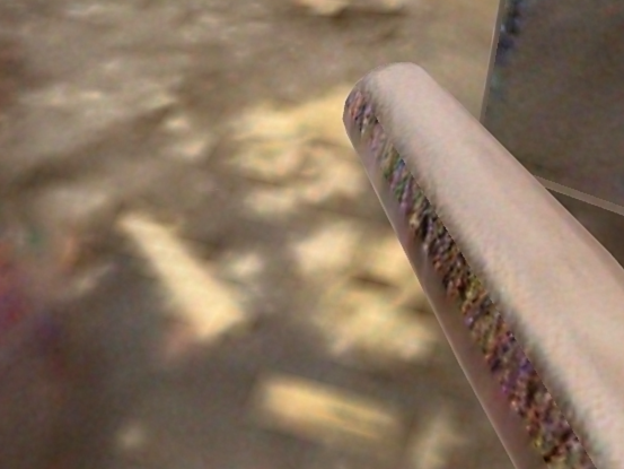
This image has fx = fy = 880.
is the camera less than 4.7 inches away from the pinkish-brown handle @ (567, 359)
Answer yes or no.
No

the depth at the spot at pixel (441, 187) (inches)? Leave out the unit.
9.3

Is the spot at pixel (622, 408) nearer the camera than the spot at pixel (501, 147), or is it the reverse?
spot at pixel (622, 408)

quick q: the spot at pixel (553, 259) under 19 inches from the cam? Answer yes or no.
Yes

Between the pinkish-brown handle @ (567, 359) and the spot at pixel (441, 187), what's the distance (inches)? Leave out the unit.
2.5

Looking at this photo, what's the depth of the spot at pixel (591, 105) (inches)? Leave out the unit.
9.9

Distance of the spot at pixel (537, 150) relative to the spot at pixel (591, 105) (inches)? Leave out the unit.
1.0

